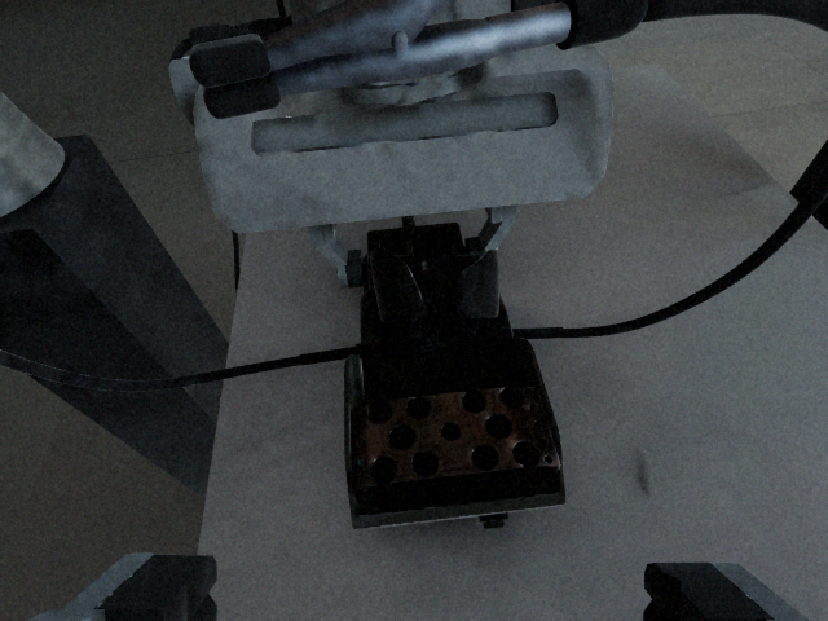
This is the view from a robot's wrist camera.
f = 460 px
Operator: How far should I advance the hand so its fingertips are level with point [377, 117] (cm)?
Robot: I'd say 12.9 cm.
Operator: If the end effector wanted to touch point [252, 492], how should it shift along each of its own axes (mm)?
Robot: Using the gripper's own axes, the move from the fingertips to point [252, 492] is 82 mm left, 40 mm down and 139 mm forward.
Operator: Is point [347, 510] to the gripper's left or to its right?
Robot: left
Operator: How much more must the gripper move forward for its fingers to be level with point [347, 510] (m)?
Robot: About 0.131 m along the axis.
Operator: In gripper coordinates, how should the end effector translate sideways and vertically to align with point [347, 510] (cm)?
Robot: Move the gripper 3.5 cm left and 4.5 cm down.
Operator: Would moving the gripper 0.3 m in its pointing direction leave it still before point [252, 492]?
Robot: no
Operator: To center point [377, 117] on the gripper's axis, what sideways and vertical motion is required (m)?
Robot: To line the gripper up with point [377, 117] in its own frame, it should move 0.020 m left and 0.138 m up.
